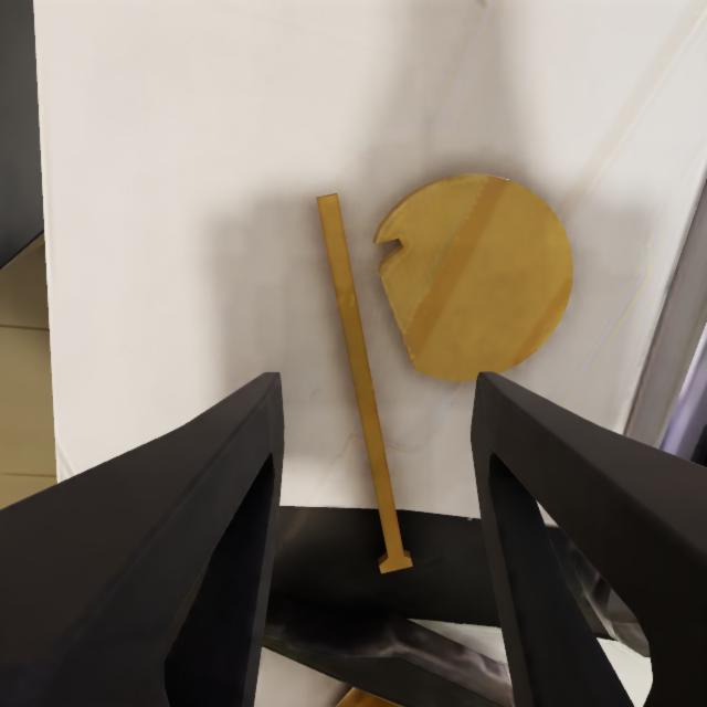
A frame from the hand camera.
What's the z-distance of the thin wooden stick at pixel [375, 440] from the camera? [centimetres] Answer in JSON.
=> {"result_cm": 17.0}
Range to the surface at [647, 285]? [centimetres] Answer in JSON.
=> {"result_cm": 16.6}
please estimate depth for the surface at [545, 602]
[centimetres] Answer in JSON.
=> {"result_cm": 8.4}
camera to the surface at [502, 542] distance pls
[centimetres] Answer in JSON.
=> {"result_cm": 9.0}
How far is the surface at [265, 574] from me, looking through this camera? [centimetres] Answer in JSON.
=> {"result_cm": 9.1}
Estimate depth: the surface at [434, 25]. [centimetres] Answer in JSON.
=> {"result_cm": 13.7}
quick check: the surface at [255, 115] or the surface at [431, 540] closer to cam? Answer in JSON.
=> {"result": "surface at [255, 115]"}
